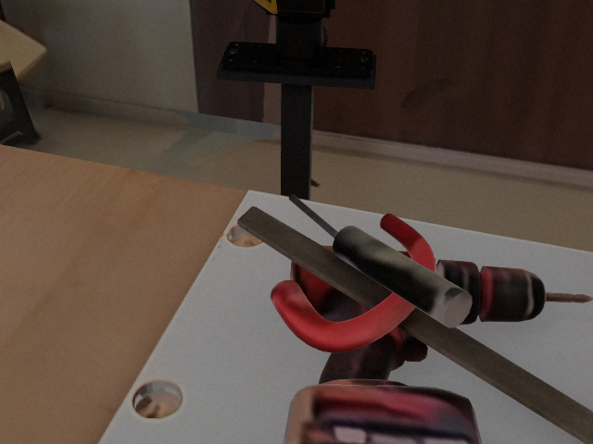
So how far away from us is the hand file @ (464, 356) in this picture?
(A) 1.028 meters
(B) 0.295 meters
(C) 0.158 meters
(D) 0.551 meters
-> D
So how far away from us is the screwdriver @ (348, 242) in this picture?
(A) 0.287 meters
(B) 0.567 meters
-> B
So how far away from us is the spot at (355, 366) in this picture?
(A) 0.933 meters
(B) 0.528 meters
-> B
